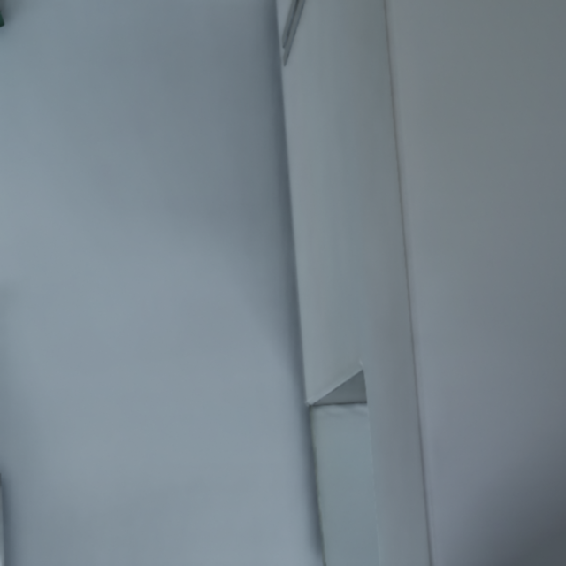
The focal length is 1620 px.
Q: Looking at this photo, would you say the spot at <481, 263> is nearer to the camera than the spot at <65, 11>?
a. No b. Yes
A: b.
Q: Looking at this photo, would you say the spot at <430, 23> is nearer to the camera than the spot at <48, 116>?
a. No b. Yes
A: b.
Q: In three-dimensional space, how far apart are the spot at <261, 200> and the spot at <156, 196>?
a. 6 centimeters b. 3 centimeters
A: a.
